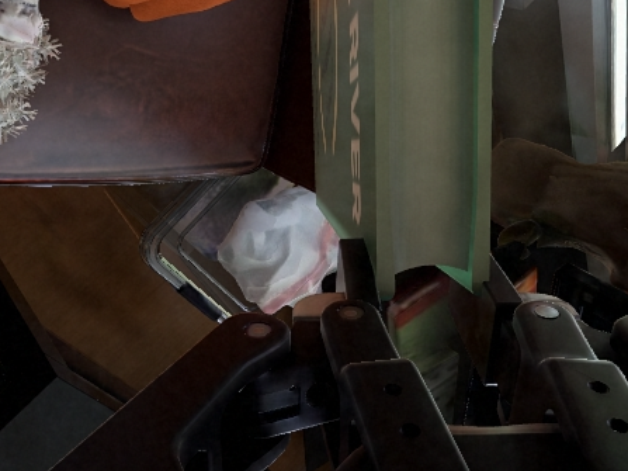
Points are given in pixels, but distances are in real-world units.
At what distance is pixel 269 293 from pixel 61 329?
498 millimetres

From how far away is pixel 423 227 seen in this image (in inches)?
5.57

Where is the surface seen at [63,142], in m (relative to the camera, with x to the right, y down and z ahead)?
(-0.247, -0.092, 0.613)

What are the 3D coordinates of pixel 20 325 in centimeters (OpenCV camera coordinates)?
(-38.8, 11.9, 82.2)

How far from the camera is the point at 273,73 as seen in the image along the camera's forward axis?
74.9 centimetres

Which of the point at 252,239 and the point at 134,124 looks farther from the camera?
the point at 252,239

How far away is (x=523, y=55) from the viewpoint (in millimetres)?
1381

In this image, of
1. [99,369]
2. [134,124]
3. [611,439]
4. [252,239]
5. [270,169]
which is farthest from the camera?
[99,369]

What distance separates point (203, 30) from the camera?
25.25 inches

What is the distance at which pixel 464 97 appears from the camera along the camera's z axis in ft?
0.452

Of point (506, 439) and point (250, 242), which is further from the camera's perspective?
point (250, 242)

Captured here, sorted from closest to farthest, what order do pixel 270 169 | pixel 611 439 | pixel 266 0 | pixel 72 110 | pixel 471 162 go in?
pixel 611 439 → pixel 471 162 → pixel 72 110 → pixel 266 0 → pixel 270 169

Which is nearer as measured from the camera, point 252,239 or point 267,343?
point 267,343

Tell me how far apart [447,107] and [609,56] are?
3.640 ft

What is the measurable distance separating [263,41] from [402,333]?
2.715 feet

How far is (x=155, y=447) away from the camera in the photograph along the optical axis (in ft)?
0.283

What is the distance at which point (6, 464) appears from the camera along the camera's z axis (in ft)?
2.468

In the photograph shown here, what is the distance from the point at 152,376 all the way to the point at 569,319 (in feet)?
4.761

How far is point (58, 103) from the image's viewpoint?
58.5 centimetres

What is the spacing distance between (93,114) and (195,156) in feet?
0.456

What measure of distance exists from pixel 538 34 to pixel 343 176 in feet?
4.116

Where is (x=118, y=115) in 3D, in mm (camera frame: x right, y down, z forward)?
(-198, -121, 629)

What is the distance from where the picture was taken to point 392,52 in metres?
0.136
